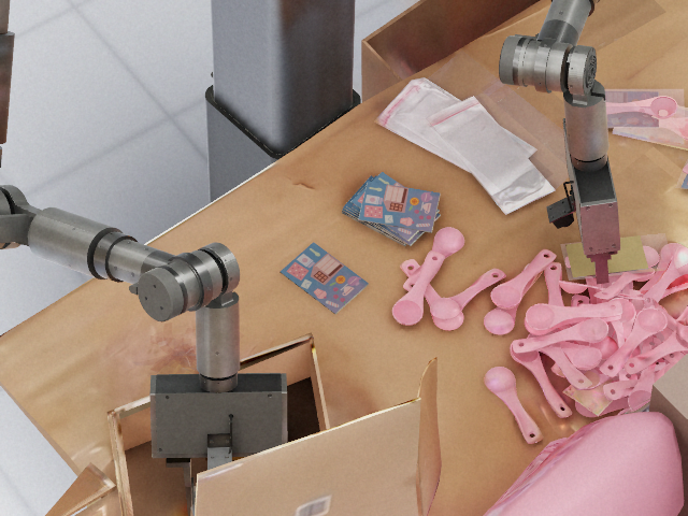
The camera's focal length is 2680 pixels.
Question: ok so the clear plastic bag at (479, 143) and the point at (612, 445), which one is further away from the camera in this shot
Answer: clear plastic bag at (479, 143)

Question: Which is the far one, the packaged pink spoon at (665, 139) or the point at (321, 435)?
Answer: packaged pink spoon at (665, 139)

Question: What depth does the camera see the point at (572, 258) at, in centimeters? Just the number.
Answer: 327

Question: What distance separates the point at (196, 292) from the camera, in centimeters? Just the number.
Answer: 284

